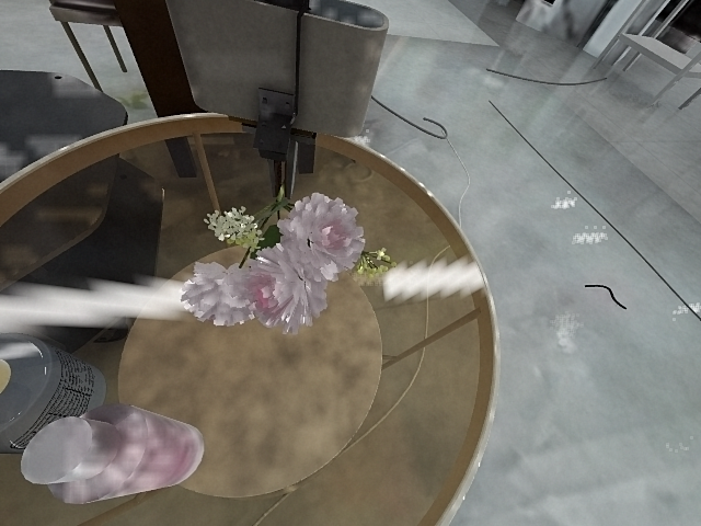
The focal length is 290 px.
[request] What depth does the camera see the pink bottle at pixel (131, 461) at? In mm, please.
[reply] Roughly 134 millimetres from the viewpoint.
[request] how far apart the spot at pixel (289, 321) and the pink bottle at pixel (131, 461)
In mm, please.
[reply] Roughly 111 millimetres in a straight line.
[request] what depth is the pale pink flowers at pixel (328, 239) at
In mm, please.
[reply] That's 221 millimetres.
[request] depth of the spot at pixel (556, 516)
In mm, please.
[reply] It's 650 millimetres away.
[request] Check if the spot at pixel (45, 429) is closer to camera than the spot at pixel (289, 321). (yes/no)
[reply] yes
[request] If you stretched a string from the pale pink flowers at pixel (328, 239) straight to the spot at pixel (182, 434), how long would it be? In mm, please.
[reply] Estimated: 163 millimetres.
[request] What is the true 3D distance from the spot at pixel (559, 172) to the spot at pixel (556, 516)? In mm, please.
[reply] The distance is about 1431 millimetres.
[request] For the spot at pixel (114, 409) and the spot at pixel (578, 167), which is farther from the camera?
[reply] That would be the spot at pixel (578, 167).
